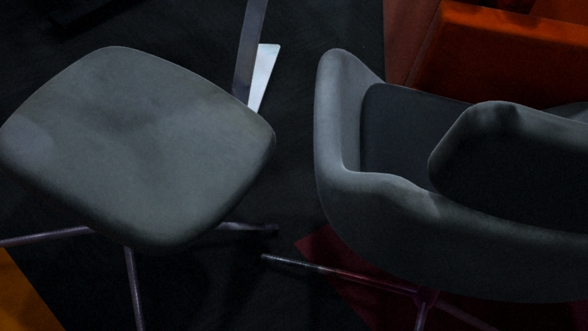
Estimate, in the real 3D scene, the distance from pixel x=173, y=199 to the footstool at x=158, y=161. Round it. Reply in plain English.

Straight line: 10 centimetres.

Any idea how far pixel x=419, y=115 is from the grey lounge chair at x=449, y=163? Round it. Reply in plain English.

It's about 71 centimetres.

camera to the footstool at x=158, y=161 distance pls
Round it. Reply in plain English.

227 centimetres from the camera.

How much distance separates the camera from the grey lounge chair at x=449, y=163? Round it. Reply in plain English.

It's 180 centimetres away.

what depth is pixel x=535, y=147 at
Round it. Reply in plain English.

Close to 170 centimetres.

